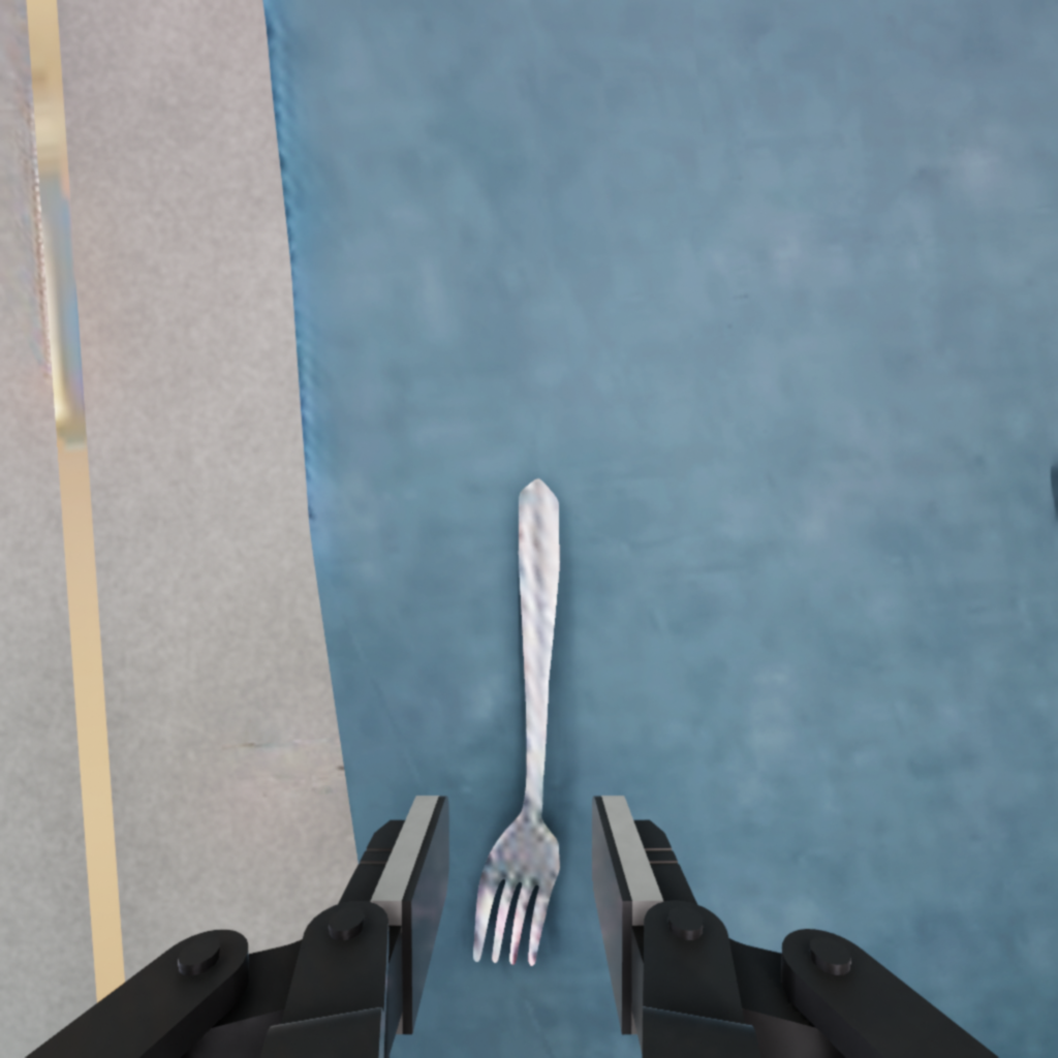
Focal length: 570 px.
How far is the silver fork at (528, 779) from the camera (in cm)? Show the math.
Physical size ≈ 16.6 cm
Opposite edges: (510, 960), (558, 502)
Size in the image = √((558 − 510)² + (960 − 502)²) = 461 px
Distance = focal length × physical size ÷ size in the image = 570 × 16.6 ÷ 461 = 20.5 cm
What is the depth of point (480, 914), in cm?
20.7
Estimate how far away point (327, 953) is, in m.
0.079
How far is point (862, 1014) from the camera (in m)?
0.069
